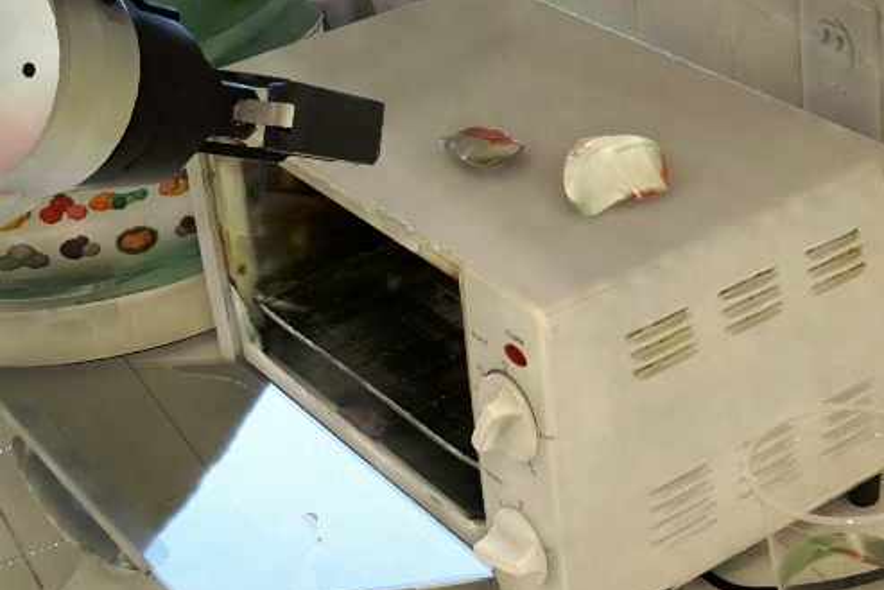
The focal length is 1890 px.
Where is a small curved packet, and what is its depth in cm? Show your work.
Location: (603, 167)
Edge pixels: (563, 184), (662, 152)
Span in the image = √((662 - 563)² + (184 - 152)²) = 104 px
Real span ≈ 5.2 cm
Distance from the camera = focal length × real span / span in the image = 1890 × 5.2 / 104 = 94.5 cm
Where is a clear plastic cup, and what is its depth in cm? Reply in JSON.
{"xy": [856, 556], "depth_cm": 82.3}
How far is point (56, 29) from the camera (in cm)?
63.8
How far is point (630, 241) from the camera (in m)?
0.857
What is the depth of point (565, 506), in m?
0.852
